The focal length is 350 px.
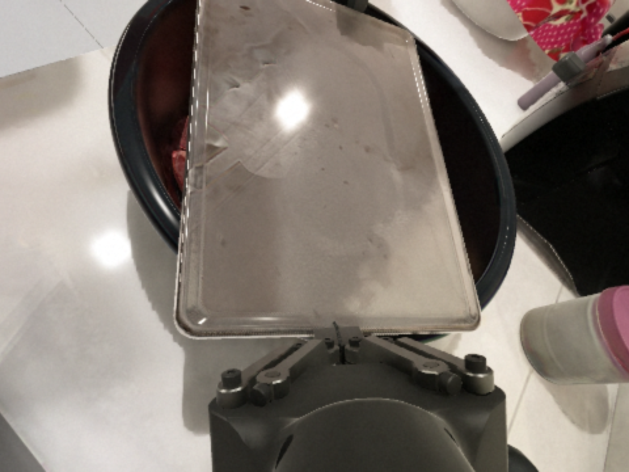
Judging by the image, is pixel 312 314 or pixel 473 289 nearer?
pixel 312 314

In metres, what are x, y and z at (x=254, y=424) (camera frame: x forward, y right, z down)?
(0.099, -0.017, 0.053)

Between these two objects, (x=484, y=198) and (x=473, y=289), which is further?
(x=484, y=198)

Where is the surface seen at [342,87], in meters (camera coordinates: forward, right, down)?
(0.311, 0.024, -0.131)

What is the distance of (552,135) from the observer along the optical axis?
456 millimetres

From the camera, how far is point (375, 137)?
30.5 cm

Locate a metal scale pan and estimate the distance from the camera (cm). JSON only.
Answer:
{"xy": [296, 92], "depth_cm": 28.6}

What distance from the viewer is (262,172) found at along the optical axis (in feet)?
0.800

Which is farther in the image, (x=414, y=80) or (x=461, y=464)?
(x=414, y=80)

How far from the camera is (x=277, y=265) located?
223 millimetres

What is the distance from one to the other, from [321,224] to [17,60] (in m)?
1.568

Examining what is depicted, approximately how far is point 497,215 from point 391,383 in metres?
0.310

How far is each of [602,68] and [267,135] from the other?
481 millimetres

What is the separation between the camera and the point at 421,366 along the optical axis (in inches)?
4.55

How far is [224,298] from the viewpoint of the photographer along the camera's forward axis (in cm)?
20.1

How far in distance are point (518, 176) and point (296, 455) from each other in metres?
0.539

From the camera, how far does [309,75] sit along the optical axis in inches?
11.80

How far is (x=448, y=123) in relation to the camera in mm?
444

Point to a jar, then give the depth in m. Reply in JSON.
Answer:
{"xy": [578, 349], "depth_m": 0.394}
